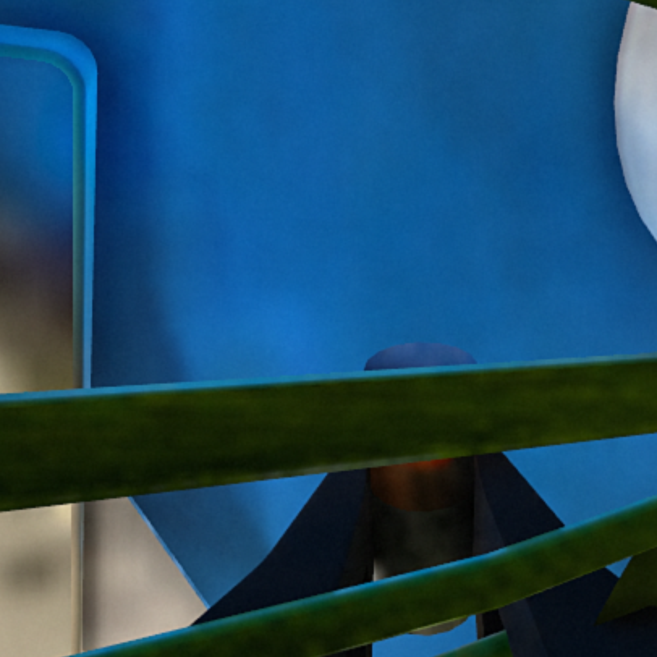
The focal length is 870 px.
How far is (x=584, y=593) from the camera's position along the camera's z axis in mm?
71

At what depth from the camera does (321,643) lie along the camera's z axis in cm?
3.9

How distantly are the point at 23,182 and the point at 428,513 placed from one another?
3.81 inches

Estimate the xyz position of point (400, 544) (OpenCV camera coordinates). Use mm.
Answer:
(9, 27, 110)

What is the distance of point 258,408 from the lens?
0.022 m

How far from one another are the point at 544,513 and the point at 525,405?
2.62 inches

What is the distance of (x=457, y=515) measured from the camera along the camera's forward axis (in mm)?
108

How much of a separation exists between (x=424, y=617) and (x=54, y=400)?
0.025 m

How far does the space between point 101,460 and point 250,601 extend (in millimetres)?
56

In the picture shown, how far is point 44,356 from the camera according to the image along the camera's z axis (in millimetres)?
176

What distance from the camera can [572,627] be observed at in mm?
66

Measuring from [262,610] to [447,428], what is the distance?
0.066 feet

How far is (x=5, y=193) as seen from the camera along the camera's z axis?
6.30 inches

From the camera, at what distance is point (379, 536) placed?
11.2 centimetres

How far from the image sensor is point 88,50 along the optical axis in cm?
17.0

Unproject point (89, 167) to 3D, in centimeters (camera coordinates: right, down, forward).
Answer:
(-4.4, -3.1, 17.0)

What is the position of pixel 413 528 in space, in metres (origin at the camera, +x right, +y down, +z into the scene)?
(0.011, 0.024, 0.108)
